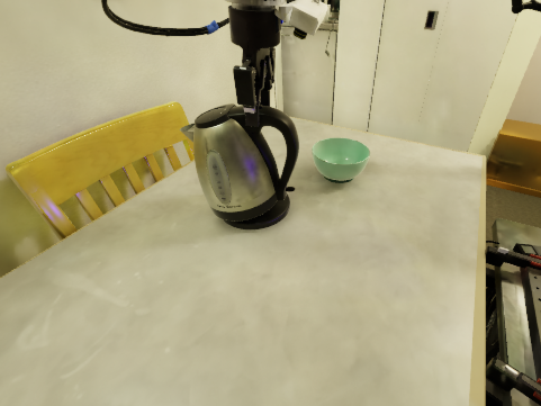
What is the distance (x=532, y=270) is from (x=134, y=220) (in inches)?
31.12

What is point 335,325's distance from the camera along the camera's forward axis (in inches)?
17.84

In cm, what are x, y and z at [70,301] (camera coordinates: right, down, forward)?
(-31.5, 15.9, 53.2)

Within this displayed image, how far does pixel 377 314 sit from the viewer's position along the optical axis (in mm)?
461

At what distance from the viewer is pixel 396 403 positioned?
364 millimetres

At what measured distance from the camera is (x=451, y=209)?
0.646m

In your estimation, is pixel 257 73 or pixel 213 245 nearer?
pixel 257 73

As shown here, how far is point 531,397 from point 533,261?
0.250 m

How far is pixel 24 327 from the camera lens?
501 millimetres

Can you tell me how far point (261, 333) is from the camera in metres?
0.456

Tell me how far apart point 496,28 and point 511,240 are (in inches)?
65.58

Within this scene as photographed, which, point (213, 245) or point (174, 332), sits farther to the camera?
point (213, 245)

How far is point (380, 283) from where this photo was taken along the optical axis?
1.656 ft

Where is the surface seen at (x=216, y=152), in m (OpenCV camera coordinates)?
(-0.090, -0.089, 0.545)

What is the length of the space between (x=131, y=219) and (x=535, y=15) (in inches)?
85.43

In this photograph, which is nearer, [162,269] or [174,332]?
[174,332]

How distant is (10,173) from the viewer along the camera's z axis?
0.613m
